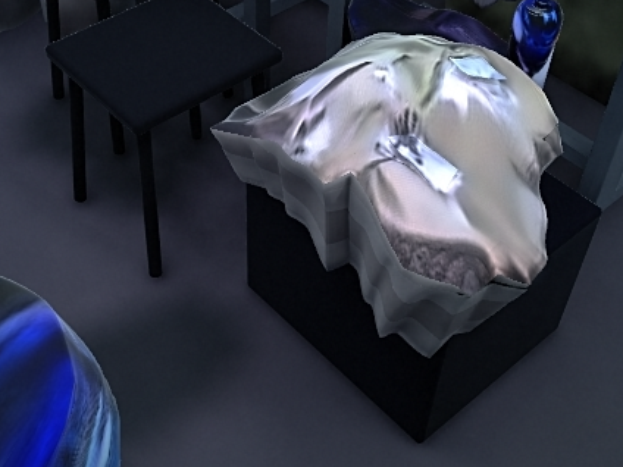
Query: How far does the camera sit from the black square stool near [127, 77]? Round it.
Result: about 1.7 m
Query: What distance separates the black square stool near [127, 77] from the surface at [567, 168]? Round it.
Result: about 1.1 m
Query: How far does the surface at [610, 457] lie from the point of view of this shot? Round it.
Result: about 1.7 m
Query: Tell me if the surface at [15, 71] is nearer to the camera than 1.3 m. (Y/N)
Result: N
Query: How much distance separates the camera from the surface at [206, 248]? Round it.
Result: about 1.9 m
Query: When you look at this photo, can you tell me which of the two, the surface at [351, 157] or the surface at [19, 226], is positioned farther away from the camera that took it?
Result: the surface at [19, 226]
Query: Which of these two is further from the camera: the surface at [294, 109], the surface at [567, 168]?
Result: the surface at [567, 168]
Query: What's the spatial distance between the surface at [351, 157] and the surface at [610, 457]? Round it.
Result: about 0.8 m
